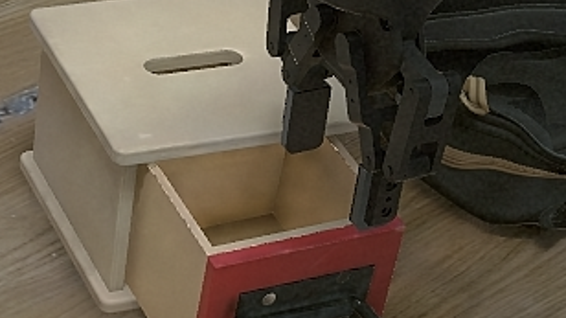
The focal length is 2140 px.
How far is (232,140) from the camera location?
115.5 centimetres

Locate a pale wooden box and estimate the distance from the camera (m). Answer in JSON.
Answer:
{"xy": [168, 67], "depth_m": 1.216}

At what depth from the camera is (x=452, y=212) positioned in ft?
4.325

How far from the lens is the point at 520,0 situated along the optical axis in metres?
1.414

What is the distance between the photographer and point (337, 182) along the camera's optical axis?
1.186 metres

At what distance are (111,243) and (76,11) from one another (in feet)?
0.483

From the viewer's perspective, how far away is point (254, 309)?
112.1cm

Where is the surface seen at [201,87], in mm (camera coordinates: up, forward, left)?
(40, 1190, 46)

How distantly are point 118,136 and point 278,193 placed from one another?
0.145m

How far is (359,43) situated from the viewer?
1.009 meters

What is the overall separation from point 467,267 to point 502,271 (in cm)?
2.1

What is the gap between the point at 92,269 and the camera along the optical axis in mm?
1208

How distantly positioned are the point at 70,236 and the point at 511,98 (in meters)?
0.286

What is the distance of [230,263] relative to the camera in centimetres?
109.2

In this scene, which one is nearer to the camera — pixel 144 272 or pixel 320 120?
pixel 320 120

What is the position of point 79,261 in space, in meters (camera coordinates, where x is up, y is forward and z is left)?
(-0.059, 1.213, 0.116)
